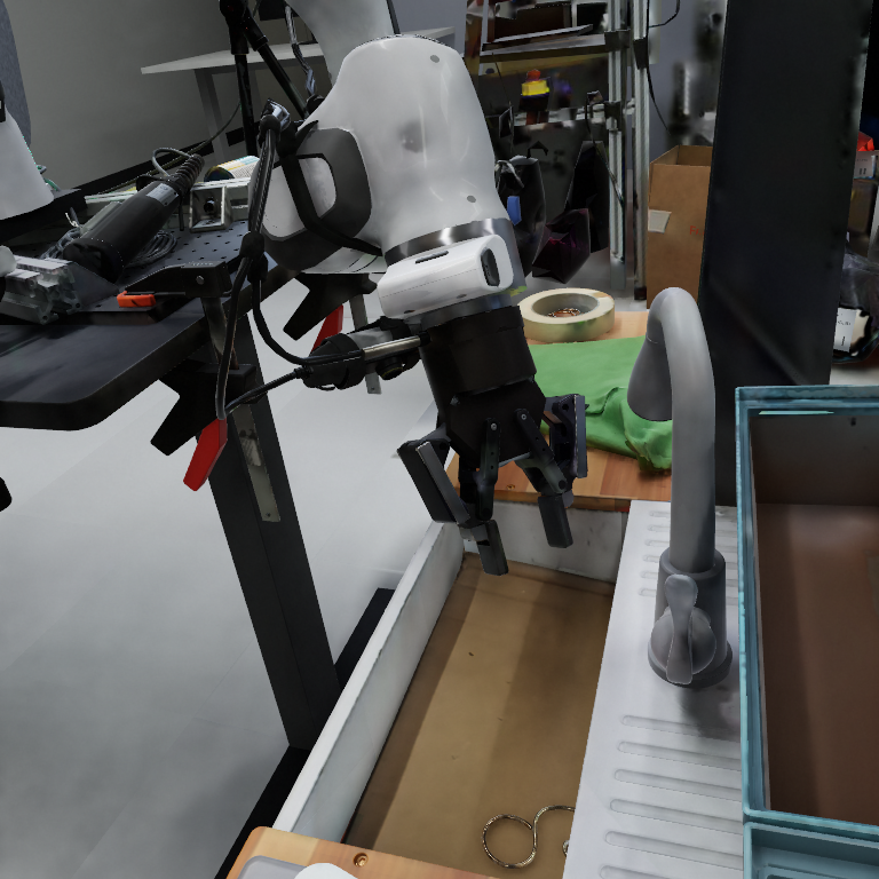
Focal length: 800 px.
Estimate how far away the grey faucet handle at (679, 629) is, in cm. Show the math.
Actual size ≈ 3.0 cm
Opposite edges: (650, 640), (702, 621)
Apparent size = √((702 − 650)² + (640 − 621)²) = 55 px
Depth = focal length × actual size / apparent size = 800 × 3.0 / 55 = 43.6 cm
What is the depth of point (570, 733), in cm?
56.7
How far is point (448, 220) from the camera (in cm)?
49.7
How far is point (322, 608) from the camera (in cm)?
144.4
